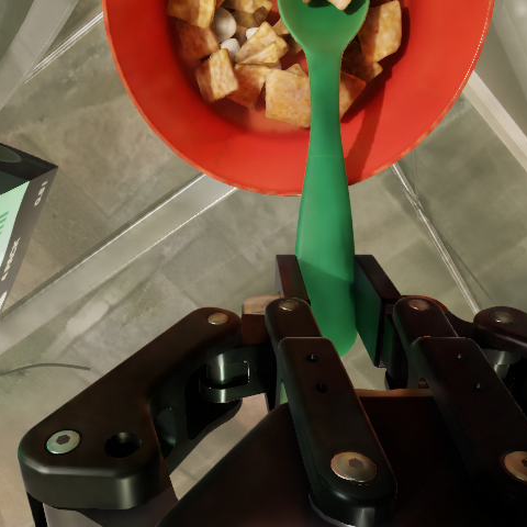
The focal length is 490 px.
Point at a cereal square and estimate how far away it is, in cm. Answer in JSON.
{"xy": [262, 59], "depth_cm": 18.7}
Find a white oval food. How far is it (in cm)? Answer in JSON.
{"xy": [228, 24], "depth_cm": 18.1}
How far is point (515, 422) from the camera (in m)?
0.080
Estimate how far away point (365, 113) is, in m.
0.196
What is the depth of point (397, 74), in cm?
19.0
